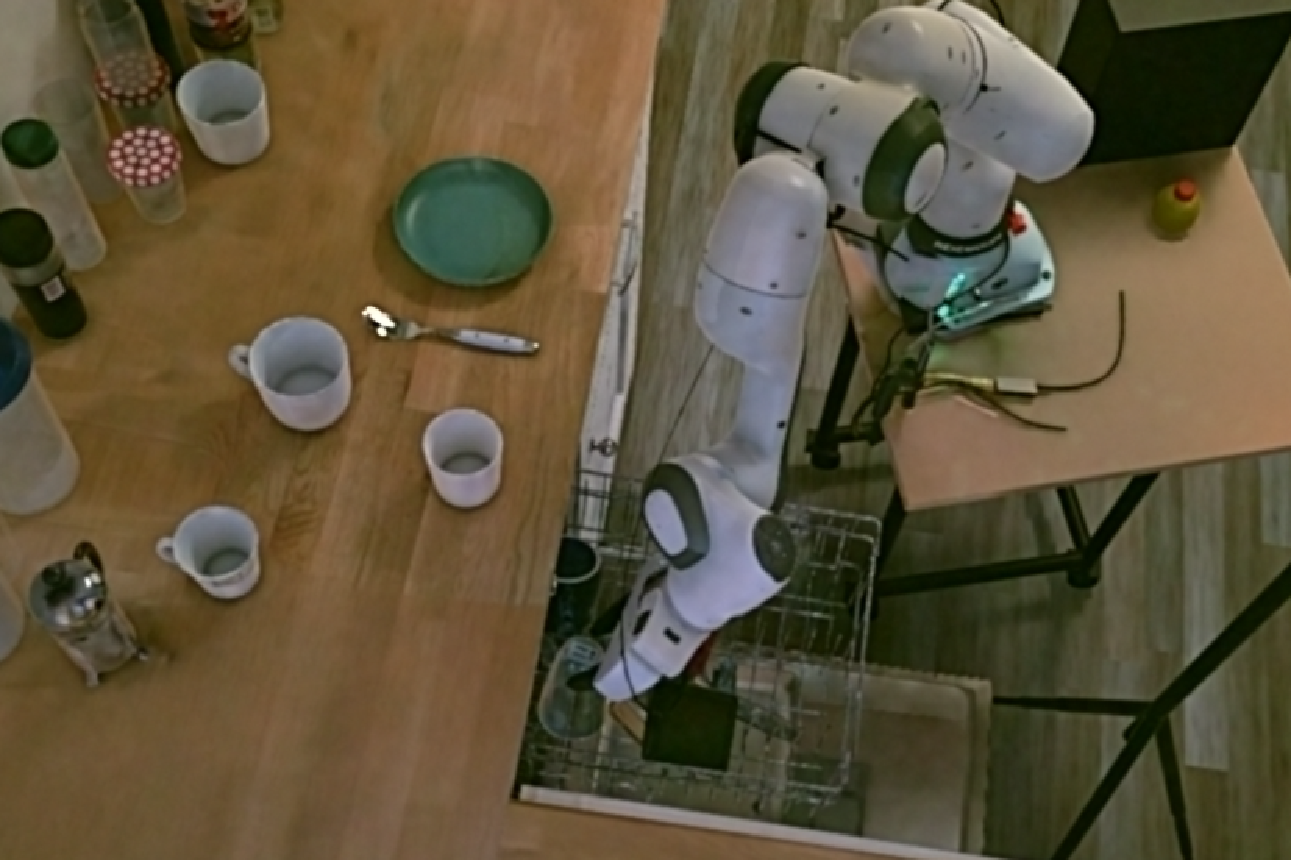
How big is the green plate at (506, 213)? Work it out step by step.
Physical size: about 18.8 cm
Opposite edges: (393, 220), (552, 220)
Size in pixels = 552 - 393 = 159 px
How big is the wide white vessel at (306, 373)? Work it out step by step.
Physical size: about 12.0 cm
Opposite edges: (267, 327), (341, 415)
Size in pixels = sqrt((341 - 267)^2 + (415 - 327)^2) = 115 px
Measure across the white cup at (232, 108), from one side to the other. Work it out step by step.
Physical size: about 9.8 cm
Opposite edges: (190, 129), (265, 92)
Size in pixels = sqrt((265 - 190)^2 + (129 - 92)^2) = 84 px
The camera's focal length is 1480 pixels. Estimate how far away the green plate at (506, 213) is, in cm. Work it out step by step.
Depth = focal length * physical size / size in pixels = 1480 * 18.8 / 159 = 175.0 cm
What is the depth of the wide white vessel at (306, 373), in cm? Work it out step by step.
Depth = focal length * physical size / size in pixels = 1480 * 12.0 / 115 = 154.4 cm
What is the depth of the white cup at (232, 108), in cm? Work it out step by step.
Depth = focal length * physical size / size in pixels = 1480 * 9.8 / 84 = 172.7 cm
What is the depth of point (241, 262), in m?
1.735
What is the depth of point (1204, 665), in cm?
171.5
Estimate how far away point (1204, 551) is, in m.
2.740
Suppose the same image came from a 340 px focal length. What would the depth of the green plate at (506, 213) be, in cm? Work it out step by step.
Depth = focal length * physical size / size in pixels = 340 * 18.8 / 159 = 40.2 cm
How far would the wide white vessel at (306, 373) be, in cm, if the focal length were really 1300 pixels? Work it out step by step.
Depth = focal length * physical size / size in pixels = 1300 * 12.0 / 115 = 135.7 cm
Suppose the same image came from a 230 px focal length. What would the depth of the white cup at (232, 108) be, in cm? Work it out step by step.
Depth = focal length * physical size / size in pixels = 230 * 9.8 / 84 = 26.8 cm
